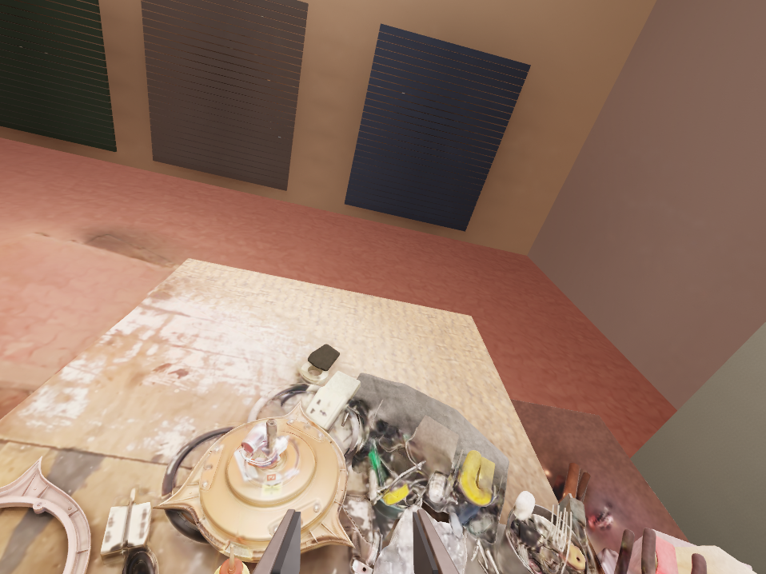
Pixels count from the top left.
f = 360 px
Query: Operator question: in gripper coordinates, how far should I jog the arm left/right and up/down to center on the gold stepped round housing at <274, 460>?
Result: 117 mm left, 56 mm down
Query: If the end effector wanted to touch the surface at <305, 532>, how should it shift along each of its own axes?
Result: 70 mm left, 150 mm down, 329 mm forward
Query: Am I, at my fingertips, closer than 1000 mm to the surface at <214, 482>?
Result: yes
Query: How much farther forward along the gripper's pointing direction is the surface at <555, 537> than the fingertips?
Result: 321 mm
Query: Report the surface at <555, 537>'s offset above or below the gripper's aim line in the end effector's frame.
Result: 153 mm down
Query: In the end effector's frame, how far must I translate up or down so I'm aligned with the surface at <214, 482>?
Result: 96 mm down
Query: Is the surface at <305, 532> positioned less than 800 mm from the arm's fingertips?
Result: yes
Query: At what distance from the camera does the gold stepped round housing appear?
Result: 508 mm
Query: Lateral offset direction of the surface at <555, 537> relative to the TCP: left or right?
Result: right
